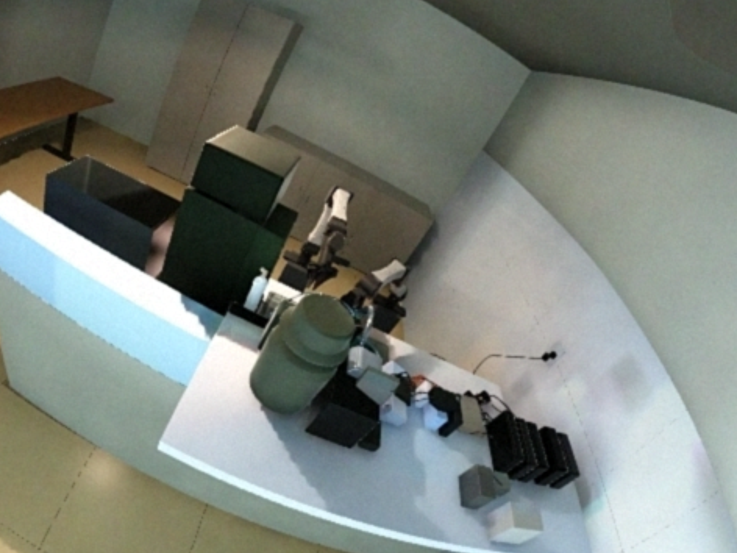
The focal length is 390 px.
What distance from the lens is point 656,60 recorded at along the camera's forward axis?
4.141 feet

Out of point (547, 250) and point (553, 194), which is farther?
point (553, 194)

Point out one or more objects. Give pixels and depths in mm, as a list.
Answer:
- carton (480, 491): 873 mm
- dark green cylinder (284, 377): 784 mm
- black box (345, 410): 802 mm
- pale box (511, 528): 804 mm

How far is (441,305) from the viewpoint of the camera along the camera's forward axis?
3.11 meters

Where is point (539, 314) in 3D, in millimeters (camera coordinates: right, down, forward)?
(922, 204, 1944)

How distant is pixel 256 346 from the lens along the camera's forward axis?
984mm

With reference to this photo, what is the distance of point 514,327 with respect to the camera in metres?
2.10

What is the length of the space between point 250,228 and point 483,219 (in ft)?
8.03

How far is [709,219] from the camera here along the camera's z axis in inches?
43.84

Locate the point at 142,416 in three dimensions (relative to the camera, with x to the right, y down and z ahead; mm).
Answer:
(-806, 519, 1175)

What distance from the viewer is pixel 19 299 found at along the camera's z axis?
0.95 metres

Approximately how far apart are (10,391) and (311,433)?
1.65 m

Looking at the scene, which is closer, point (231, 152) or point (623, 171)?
point (231, 152)

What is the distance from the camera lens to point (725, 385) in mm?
842

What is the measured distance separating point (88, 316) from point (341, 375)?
791 millimetres

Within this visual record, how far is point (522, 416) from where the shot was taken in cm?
169.7

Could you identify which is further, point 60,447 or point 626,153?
point 626,153

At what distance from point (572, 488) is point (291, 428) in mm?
1120
